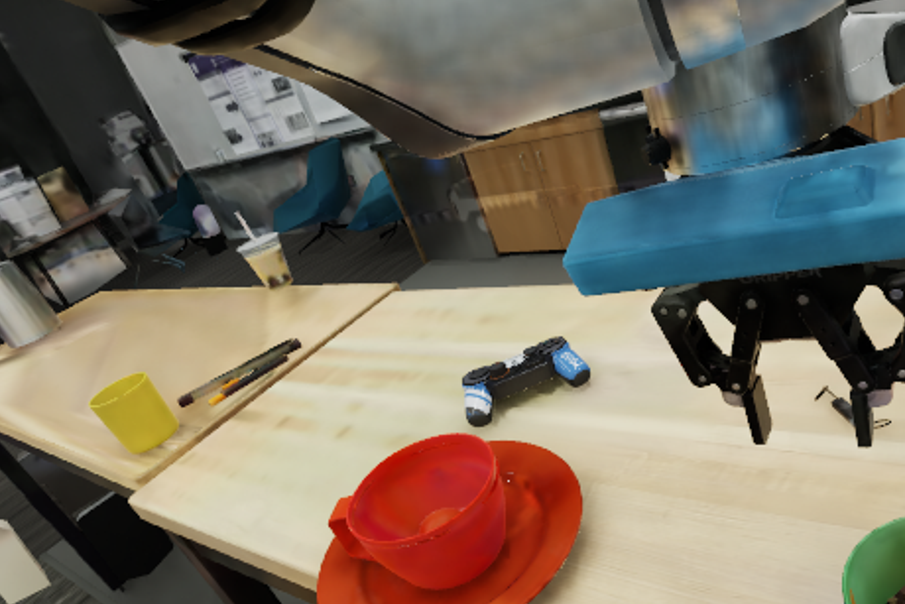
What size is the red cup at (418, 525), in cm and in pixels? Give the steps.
Actual size ≈ 13.3 cm
Edges: (370, 560), (499, 468)
Size in pixels = √((499 - 370)² + (560 - 468)²) = 158 px
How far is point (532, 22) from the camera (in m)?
0.188
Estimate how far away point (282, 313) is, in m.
1.437
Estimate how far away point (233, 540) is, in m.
0.776
